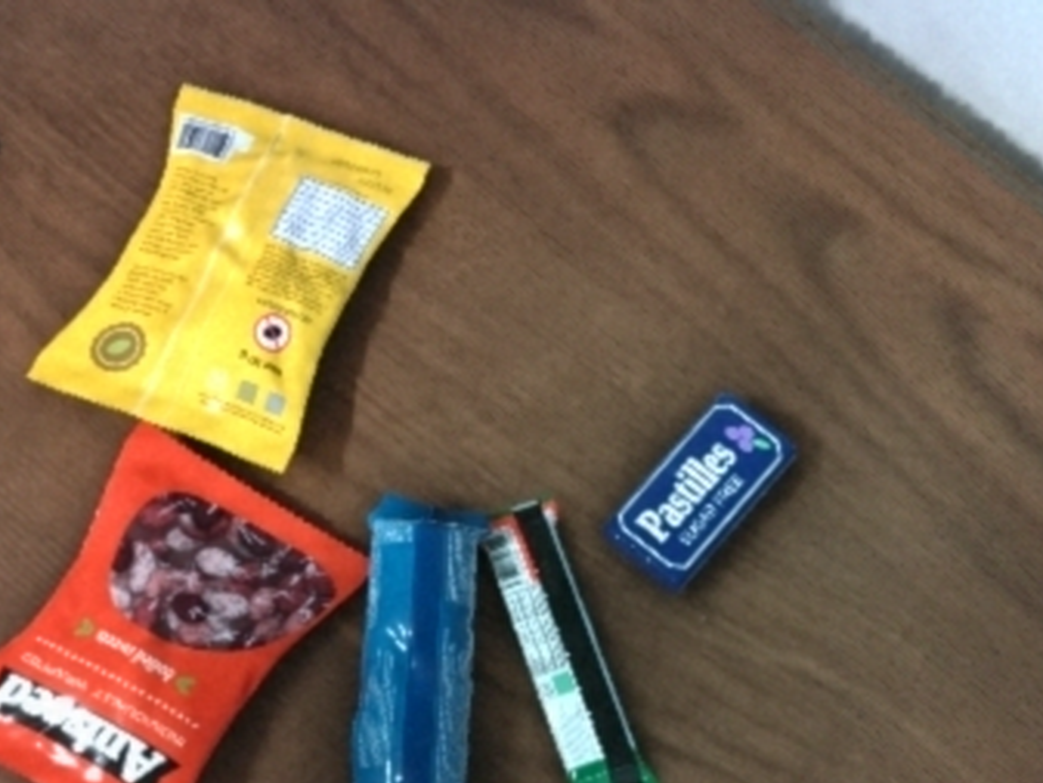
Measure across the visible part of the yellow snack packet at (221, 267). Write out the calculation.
True size ~ 9.5 cm
Endpoints: (139, 228), (334, 322)
Size in pixels = sqrt((334 - 139)**2 + (322 - 228)**2) = 216 px
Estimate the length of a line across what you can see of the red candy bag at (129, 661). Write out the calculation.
True size ~ 14.7 cm
Endpoints: (39, 782), (258, 492)
Size in pixels = sqrt((258 - 39)**2 + (782 - 492)**2) = 363 px
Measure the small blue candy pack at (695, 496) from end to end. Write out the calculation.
True size ~ 8.2 cm
Endpoints: (635, 566), (764, 417)
Size in pixels = sqrt((764 - 635)**2 + (566 - 417)**2) = 197 px
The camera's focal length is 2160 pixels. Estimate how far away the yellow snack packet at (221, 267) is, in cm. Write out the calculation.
Distance = focal length * true size / size in pixels = 2160 * 9.5 / 216 = 95.0 cm
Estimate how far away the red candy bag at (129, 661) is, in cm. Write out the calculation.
Distance = focal length * true size / size in pixels = 2160 * 14.7 / 363 = 87.5 cm
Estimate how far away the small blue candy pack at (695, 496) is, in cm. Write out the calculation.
Distance = focal length * true size / size in pixels = 2160 * 8.2 / 197 = 89.9 cm
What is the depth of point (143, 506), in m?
0.887
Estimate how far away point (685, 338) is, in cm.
93.5
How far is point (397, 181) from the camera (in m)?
0.939
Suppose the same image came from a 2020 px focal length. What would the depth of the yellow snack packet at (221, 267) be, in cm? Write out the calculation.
Distance = focal length * true size / size in pixels = 2020 * 9.5 / 216 = 88.8 cm
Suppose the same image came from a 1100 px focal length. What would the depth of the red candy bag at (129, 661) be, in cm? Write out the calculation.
Distance = focal length * true size / size in pixels = 1100 * 14.7 / 363 = 44.5 cm
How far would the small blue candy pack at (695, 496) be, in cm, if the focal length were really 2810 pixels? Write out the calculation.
Distance = focal length * true size / size in pixels = 2810 * 8.2 / 197 = 117.0 cm
